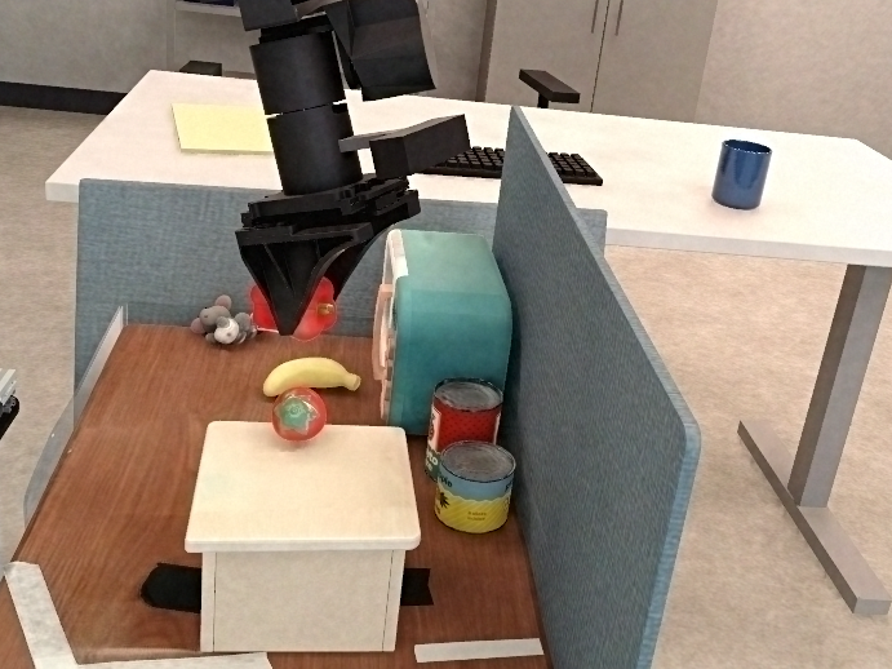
> Could you figure out which of the drawer box at (x=324, y=580) and the toy microwave at (x=429, y=318) is farther away?
The toy microwave is deeper.
> Could you figure out which of the grey plush mouse at (x=240, y=327) and the mug at (x=739, y=158) is farther away?
The mug is deeper.
> Ignore everything else; how wide is the mug at (x=739, y=158)? No need to be exact.
That'd be about 8 centimetres.
> How far into the scene is the yellow banana at (x=278, y=380), counting from the camera? No need to be exact.
Estimated at 104 centimetres.
> What distance is there between the drawer box at (x=324, y=580) and the yellow banana at (x=278, y=380)? No need to be exact.
Straight line: 37 centimetres.
